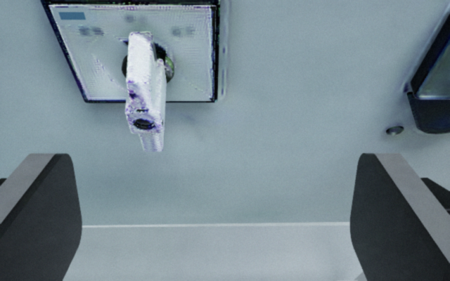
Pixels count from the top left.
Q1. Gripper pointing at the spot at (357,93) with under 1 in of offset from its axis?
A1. No

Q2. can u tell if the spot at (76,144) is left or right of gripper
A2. For the spot at (76,144), it's left.

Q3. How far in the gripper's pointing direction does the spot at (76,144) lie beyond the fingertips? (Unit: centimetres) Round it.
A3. Around 11 cm forward.

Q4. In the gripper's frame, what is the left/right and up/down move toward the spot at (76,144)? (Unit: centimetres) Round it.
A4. Shift 7 cm left and 4 cm down.

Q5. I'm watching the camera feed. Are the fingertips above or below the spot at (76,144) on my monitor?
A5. The fingertips appear below the spot at (76,144) in the picture.

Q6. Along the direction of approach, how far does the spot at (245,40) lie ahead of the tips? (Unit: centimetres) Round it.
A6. About 8 cm, forward only.

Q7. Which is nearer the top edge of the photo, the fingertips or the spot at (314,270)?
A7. The fingertips are nearer the top of the photo than the spot at (314,270).

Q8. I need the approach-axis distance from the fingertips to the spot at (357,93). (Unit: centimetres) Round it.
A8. Roughly 9 cm ahead of the tips.

